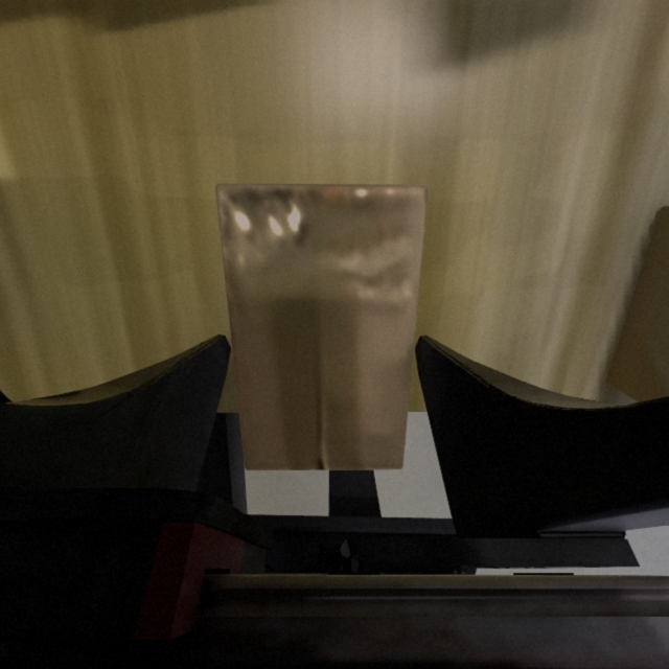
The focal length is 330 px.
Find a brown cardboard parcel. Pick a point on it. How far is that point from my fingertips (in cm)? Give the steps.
Where the fingertips would meet: at (321, 331), depth: about 14.6 cm
Brown cardboard parcel: at (341, 388), depth: about 16.0 cm
Ahead = object depth - fingertip depth = 16.0 - 14.6 = 1.4 cm
Right of the fingertips: about 0.9 cm
Down from the fingertips: about 2.7 cm
Total distance = sqrt(ahead^2 + right^2 + down^2) = sqrt(1.4^2 + 0.9^2 + 2.7^2) = 3.2 cm
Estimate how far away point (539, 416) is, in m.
0.068
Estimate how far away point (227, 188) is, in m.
0.130
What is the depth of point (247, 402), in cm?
16.2
